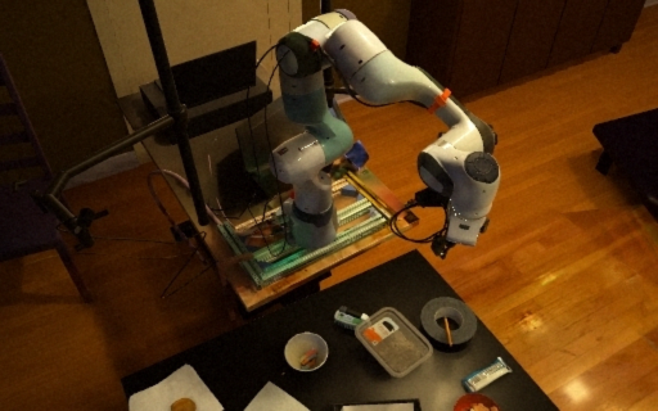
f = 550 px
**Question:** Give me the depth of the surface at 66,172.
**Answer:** roughly 1.28 meters

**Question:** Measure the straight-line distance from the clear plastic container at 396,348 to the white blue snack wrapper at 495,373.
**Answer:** roughly 0.27 meters

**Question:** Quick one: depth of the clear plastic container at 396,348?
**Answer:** roughly 1.46 meters

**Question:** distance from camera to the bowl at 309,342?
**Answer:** roughly 1.51 meters

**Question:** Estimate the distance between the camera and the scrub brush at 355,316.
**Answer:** roughly 1.53 meters

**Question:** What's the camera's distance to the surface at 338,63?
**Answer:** roughly 1.17 meters

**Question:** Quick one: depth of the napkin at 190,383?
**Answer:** roughly 1.45 meters

